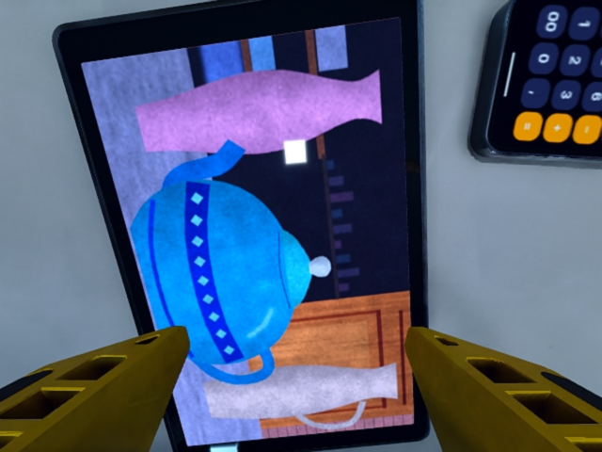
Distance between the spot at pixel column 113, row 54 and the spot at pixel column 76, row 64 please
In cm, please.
Close to 1.8 cm.
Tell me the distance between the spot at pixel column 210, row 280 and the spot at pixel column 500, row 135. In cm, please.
About 17.2 cm.
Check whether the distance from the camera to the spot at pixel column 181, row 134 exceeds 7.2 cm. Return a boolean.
true
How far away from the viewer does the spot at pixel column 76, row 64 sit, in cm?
Maybe 9.2 cm.
